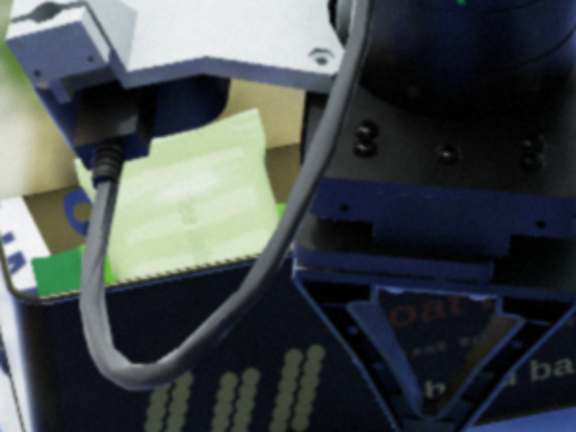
How far is the surface at (295, 316) from where the picture was taken?
1.28 metres.
For this image, determine the depth of the surface at (167, 291).
1.26 metres.
I'd like the distance from the camera to the surface at (319, 86).
1.11 metres.
What's the camera depth reading for the surface at (328, 146)?
1.00 metres.
How far into the scene is the surface at (322, 417), counting from the camera?
1.31 metres.
distance from the surface at (295, 316) to the surface at (167, 291)?
0.04 metres.
